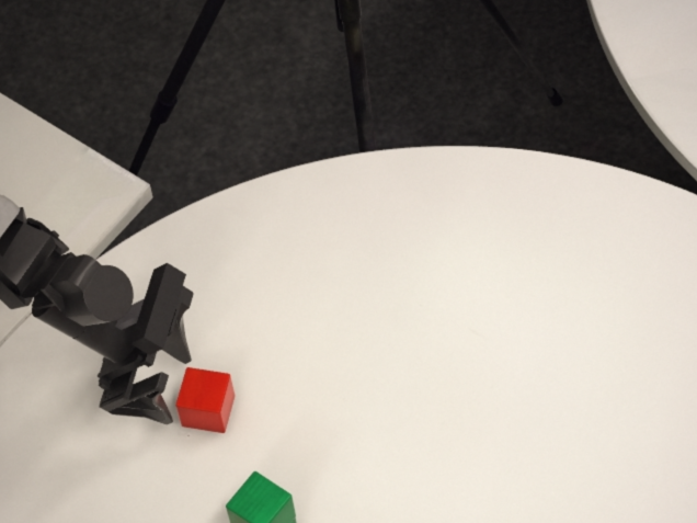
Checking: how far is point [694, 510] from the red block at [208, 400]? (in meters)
0.53
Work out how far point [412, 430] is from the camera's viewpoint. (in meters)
2.37
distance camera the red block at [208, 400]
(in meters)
2.34
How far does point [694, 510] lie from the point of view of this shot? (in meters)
2.29
